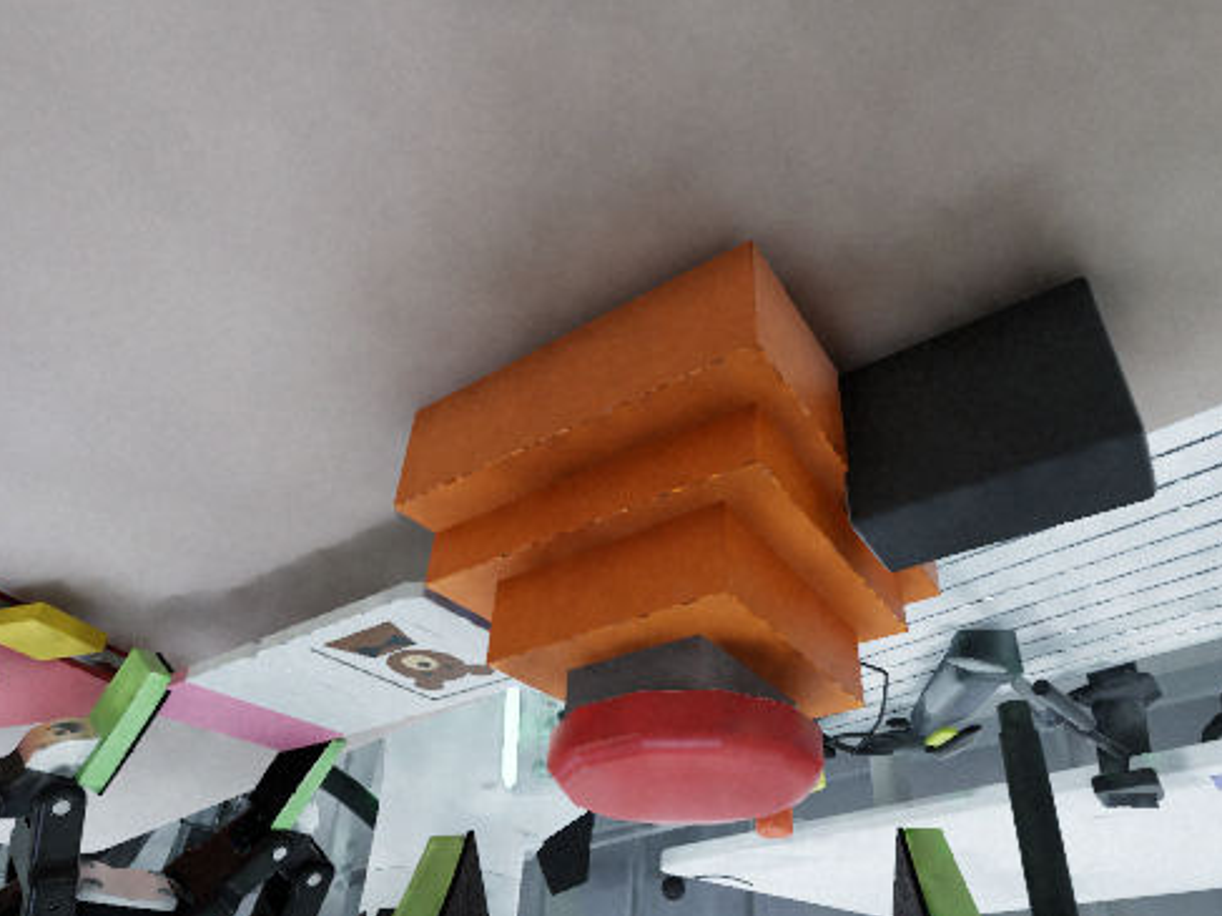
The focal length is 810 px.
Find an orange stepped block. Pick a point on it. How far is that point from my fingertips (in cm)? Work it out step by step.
Where the fingertips would meet: pixel (691, 844), depth ≈ 15.8 cm
Orange stepped block: pixel (801, 533), depth ≈ 16.2 cm
Ahead = object depth - fingertip depth = 16.2 - 15.8 = 0.4 cm
Right of the fingertips ≈ 2.2 cm
Down from the fingertips ≈ -6.1 cm
Total distance = √(ahead² + right² + down²) = √(0.4² + 2.2² + (-6.1)²) = 6.5 cm
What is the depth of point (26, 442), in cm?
20.0
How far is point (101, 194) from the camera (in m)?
0.143
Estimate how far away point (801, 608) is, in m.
0.172
